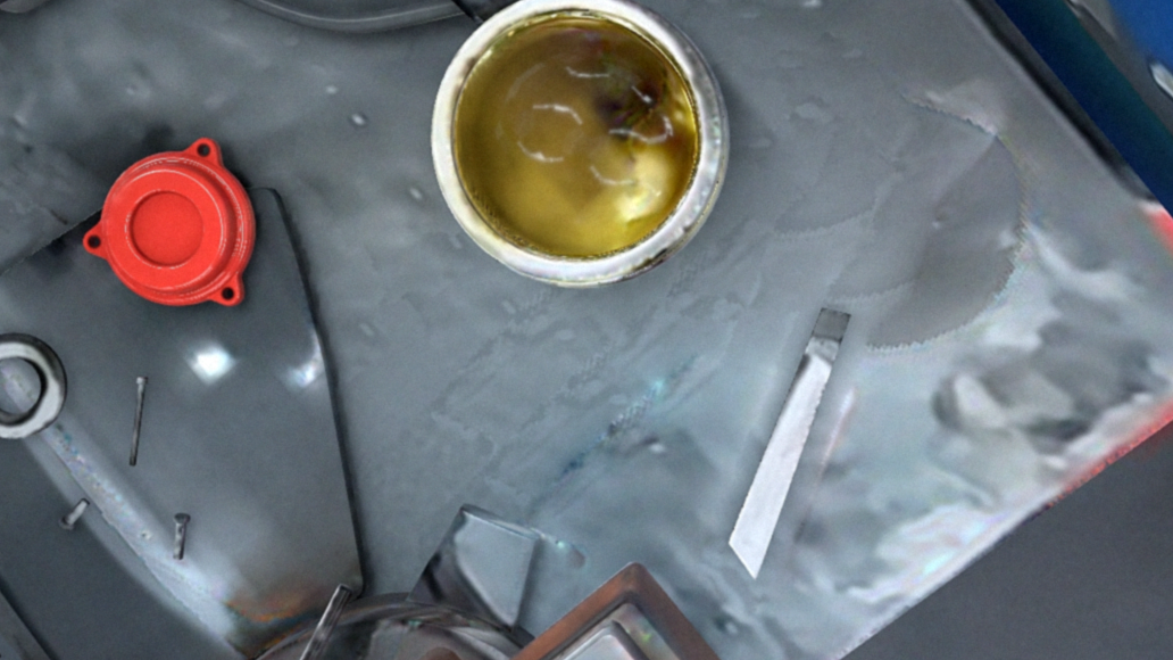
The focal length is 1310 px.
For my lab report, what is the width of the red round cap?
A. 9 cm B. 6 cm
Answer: B
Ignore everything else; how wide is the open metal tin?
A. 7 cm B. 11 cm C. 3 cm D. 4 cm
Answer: B
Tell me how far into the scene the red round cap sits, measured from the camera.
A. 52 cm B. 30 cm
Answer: A
